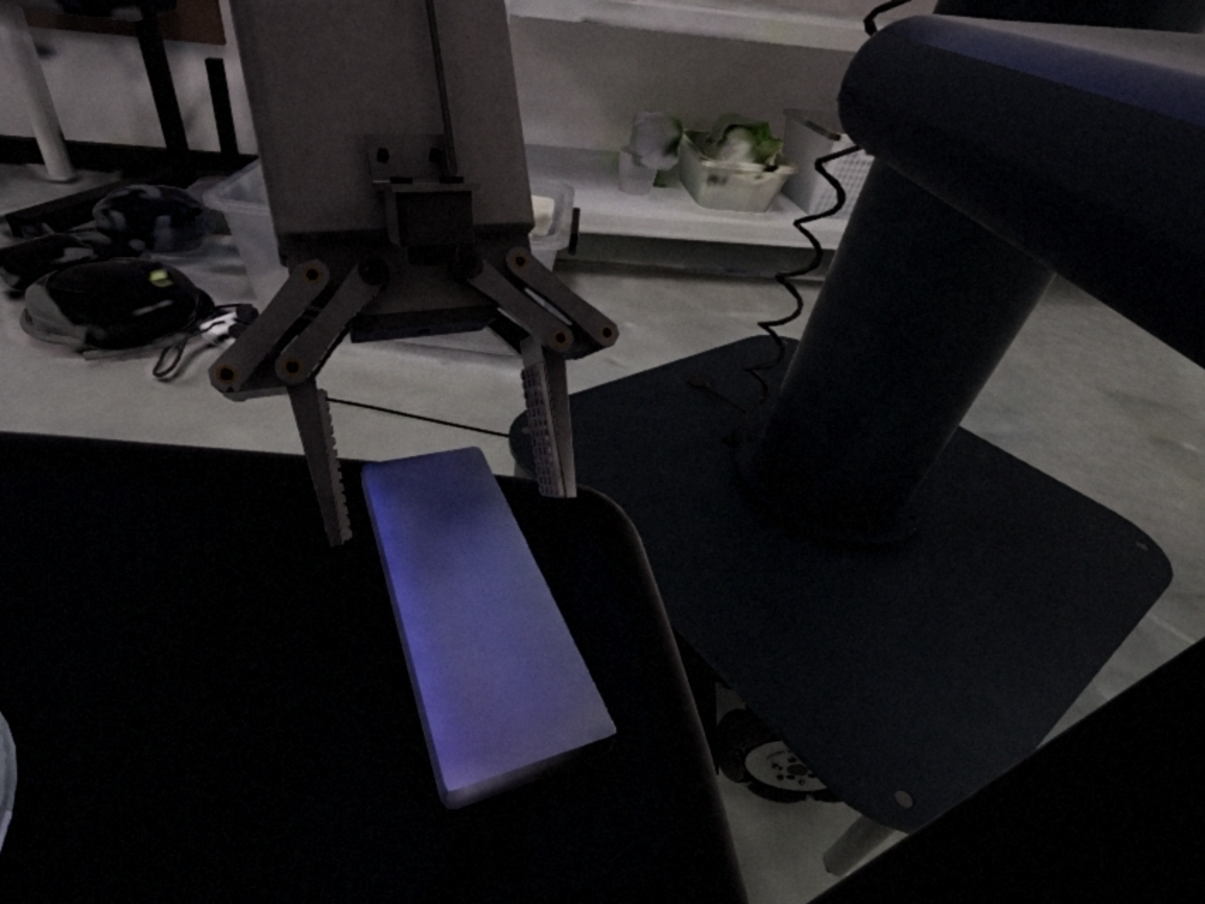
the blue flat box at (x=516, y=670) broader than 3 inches No
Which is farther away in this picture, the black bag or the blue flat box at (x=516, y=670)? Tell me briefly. Probably the black bag.
